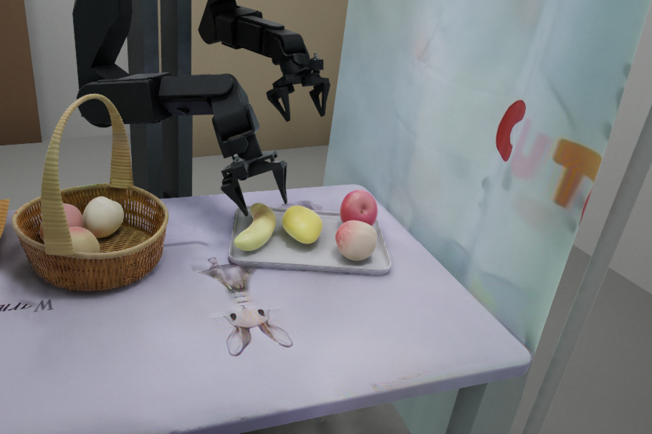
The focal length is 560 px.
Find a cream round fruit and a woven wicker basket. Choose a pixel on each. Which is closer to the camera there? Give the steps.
Cream round fruit: pixel (99, 213), depth ~ 101.8 cm
Woven wicker basket: pixel (99, 279), depth ~ 90.2 cm
Depths: 90.2 < 101.8
Answer: woven wicker basket
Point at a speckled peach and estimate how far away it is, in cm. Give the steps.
Location: (355, 243)
Edge pixels: (336, 233), (375, 246)
Size in pixels = sqrt((375 - 336)**2 + (246 - 233)**2) = 41 px
Physical size ~ 7.6 cm
Distance = focal length * physical size / size in pixels = 560 * 7.6 / 41 = 103.8 cm
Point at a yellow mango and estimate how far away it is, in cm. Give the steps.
Location: (294, 220)
Edge pixels: (283, 215), (320, 233)
Size in pixels = sqrt((320 - 283)**2 + (233 - 215)**2) = 41 px
Physical size ~ 8.1 cm
Distance = focal length * physical size / size in pixels = 560 * 8.1 / 41 = 110.6 cm
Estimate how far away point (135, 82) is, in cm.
105.5
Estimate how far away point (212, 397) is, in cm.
74.7
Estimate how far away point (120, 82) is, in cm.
106.6
